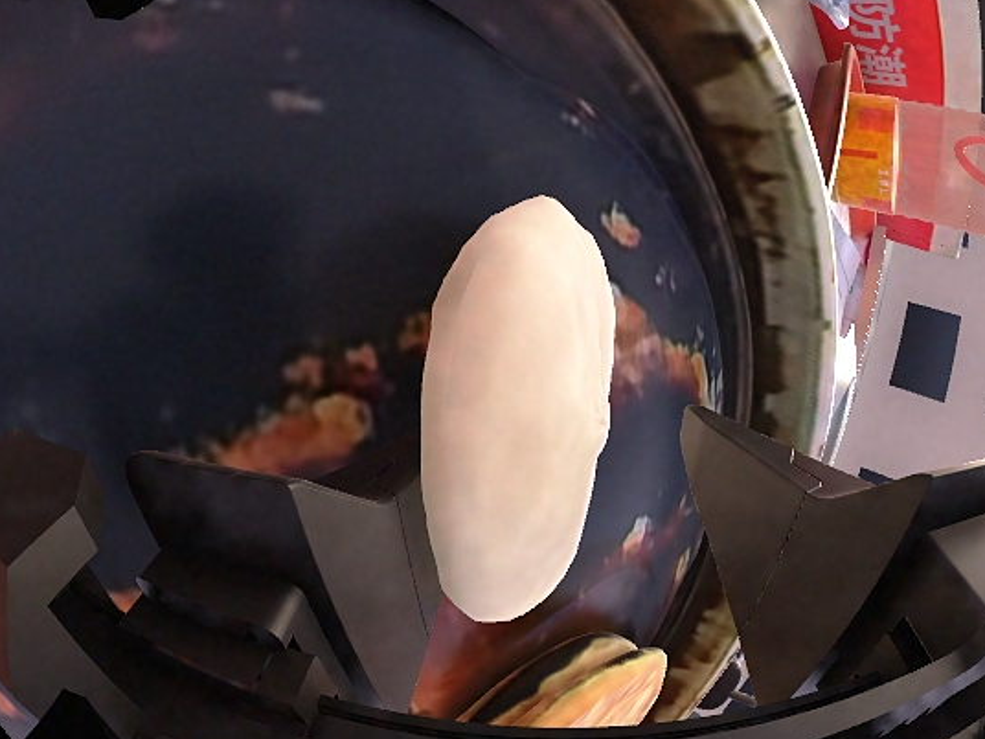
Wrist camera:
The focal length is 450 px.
Operator: If the end effector travels 160 mm straight along where it's pointed, does it stop short of the oil bottle at (886, 159)?
Robot: yes
Operator: For alignment with the oil bottle at (886, 159), what lateral step should the arm take, in millimeters?
Robot: 274 mm right
